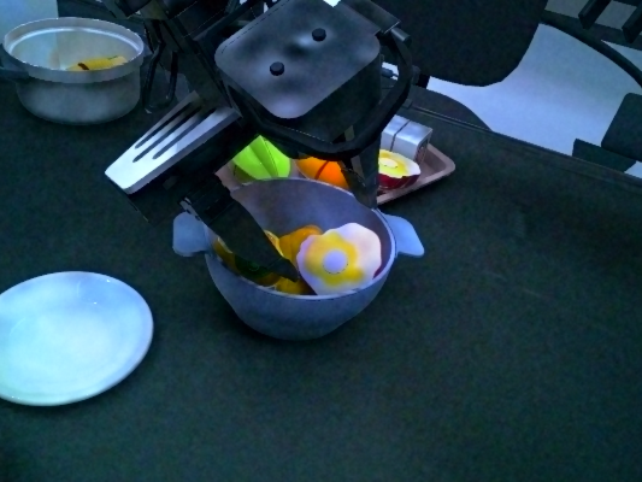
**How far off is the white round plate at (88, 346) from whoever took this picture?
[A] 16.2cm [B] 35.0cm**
B

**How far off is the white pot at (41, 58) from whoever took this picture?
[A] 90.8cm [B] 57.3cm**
B

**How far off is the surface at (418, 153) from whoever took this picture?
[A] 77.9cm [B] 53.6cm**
B

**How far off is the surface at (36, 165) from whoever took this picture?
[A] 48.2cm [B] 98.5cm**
A

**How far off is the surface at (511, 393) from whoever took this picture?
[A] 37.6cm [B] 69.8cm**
A

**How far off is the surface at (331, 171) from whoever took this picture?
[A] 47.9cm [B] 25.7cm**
A

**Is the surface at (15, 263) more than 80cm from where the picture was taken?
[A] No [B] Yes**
A

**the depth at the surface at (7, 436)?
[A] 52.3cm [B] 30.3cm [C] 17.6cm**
B

